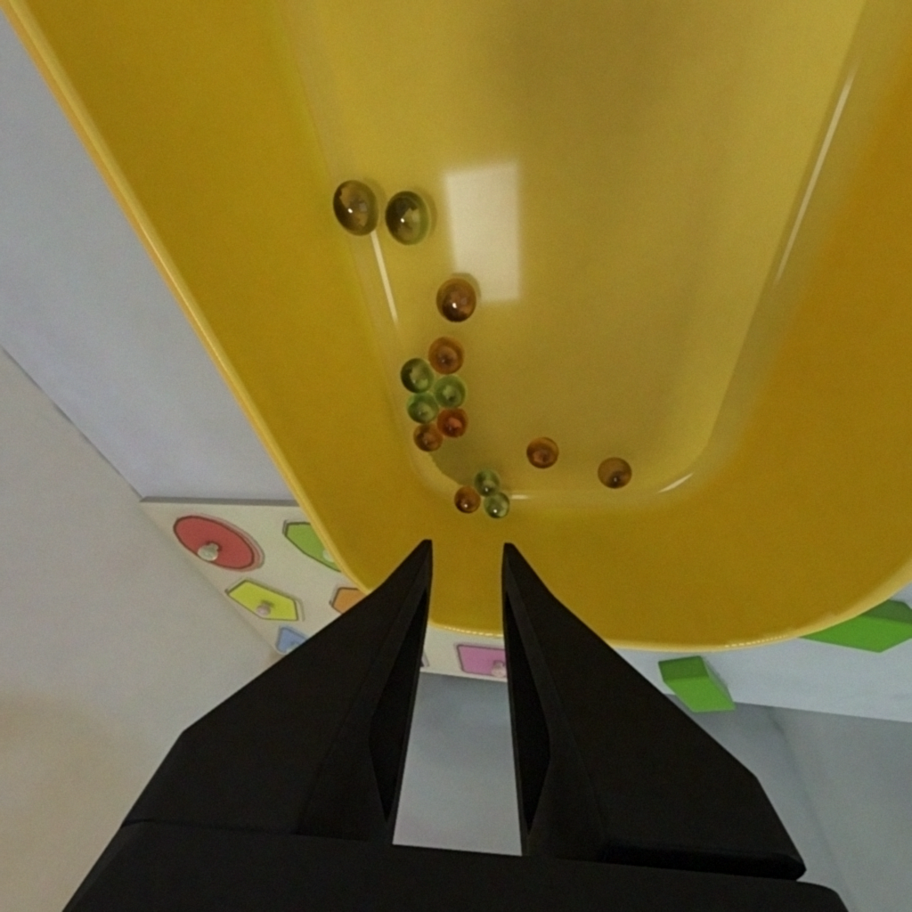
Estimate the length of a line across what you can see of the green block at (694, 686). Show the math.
True size ≈ 3.3 cm
Edges: (680, 699), (713, 671)
Size in the image = √((713 - 680)² + (699 - 671)²) = 43 px
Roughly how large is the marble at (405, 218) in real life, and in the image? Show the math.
True size ≈ 1.3 cm
Edges: (384, 218), (430, 218)
Size in the image = 430 - 384 = 46 px
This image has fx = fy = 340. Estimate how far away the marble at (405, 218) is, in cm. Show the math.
Depth = focal length · true size / size in the image = 340 · 1.3 / 46 = 9.6 cm
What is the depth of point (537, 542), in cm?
15.2
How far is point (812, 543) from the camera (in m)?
0.10
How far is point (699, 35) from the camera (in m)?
0.07
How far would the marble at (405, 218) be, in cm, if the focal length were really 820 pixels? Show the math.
Depth = focal length · true size / size in the image = 820 · 1.3 / 46 = 23.2 cm
